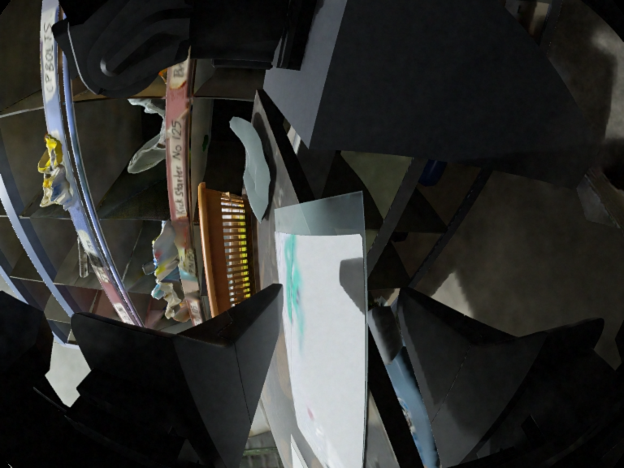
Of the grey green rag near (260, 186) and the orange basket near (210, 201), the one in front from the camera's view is the grey green rag.
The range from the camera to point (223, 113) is 68 cm.
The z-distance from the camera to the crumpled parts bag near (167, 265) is 47 cm.
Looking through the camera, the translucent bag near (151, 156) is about 36 cm away.
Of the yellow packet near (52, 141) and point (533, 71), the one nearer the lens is point (533, 71).
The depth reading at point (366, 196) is 68 cm.
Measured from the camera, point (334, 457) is 14 cm away.
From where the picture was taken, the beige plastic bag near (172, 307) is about 52 cm away.
